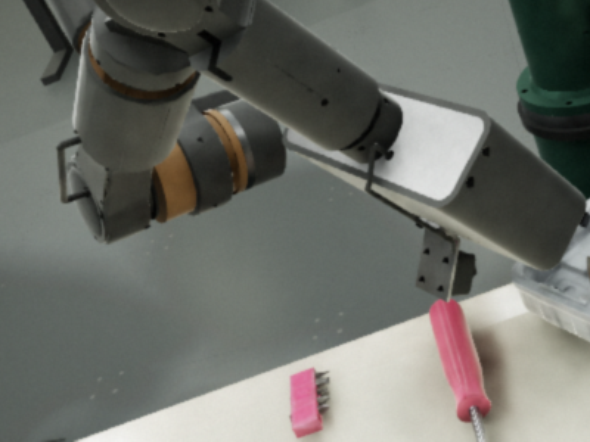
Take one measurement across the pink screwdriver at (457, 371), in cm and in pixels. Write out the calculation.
True size ≈ 2.1 cm
Endpoints: (444, 375), (480, 365)
Apparent size = √((480 - 444)² + (375 - 365)²) = 37 px
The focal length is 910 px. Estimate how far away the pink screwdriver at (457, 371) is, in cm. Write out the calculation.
Depth = focal length × true size / apparent size = 910 × 2.1 / 37 = 51.6 cm
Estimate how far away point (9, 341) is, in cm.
220.4
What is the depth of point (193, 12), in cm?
36.0
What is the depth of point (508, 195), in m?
0.413
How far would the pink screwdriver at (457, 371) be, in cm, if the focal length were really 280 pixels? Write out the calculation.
Depth = focal length × true size / apparent size = 280 × 2.1 / 37 = 15.9 cm
